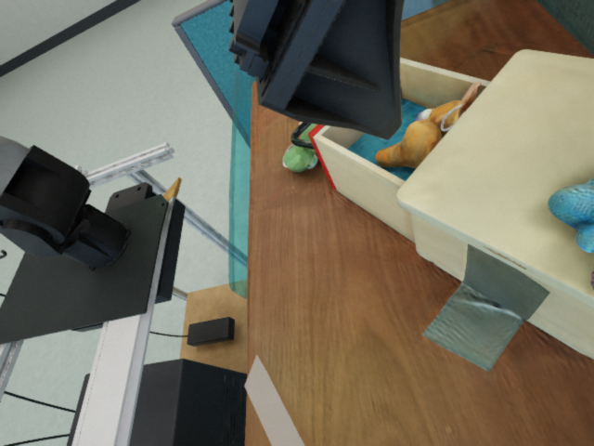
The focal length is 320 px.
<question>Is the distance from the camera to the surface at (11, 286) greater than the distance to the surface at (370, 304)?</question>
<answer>Yes.</answer>
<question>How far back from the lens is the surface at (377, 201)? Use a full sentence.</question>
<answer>Measured from the camera, the surface at (377, 201) is 28.9 cm away.</answer>
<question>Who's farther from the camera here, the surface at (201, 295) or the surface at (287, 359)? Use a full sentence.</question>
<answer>Of the surface at (201, 295) and the surface at (287, 359), the more remote from the camera is the surface at (201, 295).</answer>
